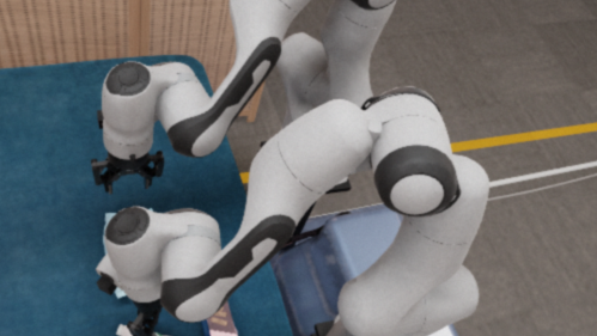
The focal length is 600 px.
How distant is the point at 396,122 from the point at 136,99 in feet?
1.399

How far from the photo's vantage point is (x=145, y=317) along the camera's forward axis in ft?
3.518

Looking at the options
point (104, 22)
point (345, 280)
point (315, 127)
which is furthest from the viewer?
point (104, 22)

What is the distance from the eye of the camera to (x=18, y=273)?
1.248 m

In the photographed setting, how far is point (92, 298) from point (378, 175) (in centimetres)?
76.9

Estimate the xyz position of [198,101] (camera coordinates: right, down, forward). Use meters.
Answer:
(-0.170, -0.113, 1.011)

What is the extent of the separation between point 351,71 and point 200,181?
50.7cm

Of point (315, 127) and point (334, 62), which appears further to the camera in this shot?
point (334, 62)

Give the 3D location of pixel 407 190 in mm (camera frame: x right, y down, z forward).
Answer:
(136, 28, 747)

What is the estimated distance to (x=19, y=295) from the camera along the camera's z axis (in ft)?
4.014

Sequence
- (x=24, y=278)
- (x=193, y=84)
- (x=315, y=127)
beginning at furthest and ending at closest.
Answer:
(x=24, y=278), (x=193, y=84), (x=315, y=127)

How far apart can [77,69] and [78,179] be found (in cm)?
34.5

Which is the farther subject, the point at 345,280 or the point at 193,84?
the point at 345,280

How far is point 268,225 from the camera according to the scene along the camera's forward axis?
826 mm

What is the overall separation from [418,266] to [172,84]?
0.506 meters

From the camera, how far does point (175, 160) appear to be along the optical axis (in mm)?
1491

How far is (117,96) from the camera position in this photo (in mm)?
955

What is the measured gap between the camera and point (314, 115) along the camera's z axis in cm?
80.9

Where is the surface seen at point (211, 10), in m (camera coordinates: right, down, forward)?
(-0.288, -0.522, 1.972)

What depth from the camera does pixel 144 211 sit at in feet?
3.040

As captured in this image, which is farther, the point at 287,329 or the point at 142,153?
the point at 287,329

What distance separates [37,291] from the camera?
1237 millimetres

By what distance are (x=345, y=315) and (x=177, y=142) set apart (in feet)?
1.309
